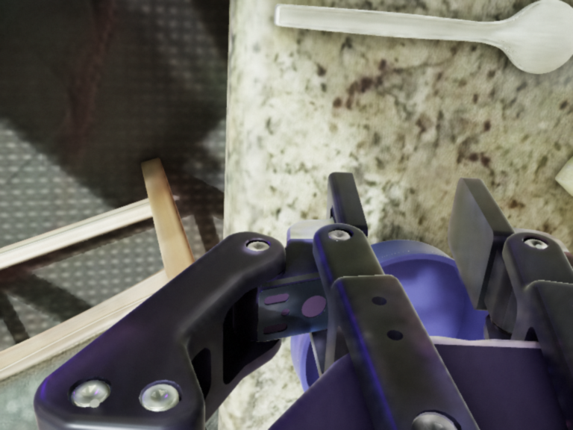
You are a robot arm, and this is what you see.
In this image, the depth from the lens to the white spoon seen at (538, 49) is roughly 28 cm.
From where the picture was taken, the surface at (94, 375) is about 8 cm away.
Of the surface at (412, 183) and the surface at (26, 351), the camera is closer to the surface at (412, 183).
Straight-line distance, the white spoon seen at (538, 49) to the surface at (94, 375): 27 cm.
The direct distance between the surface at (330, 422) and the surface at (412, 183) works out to 24 cm.
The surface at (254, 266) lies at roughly 11 cm from the camera.
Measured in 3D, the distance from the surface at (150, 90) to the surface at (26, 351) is 65 cm.
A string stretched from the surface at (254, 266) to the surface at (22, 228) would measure 123 cm.
